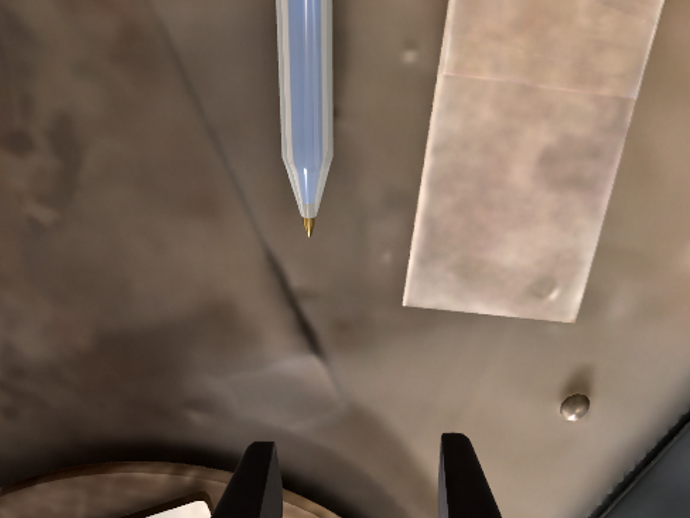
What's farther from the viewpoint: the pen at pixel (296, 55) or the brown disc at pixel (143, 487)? The brown disc is further away.
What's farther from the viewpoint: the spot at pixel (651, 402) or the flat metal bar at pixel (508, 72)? The spot at pixel (651, 402) is further away.
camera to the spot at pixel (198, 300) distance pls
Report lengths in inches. Somewhere near 8.0 in.
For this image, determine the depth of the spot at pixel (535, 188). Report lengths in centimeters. That's 18.2 cm.
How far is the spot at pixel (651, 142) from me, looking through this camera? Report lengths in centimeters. It's about 17.9 cm away.
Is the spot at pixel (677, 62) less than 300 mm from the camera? Yep
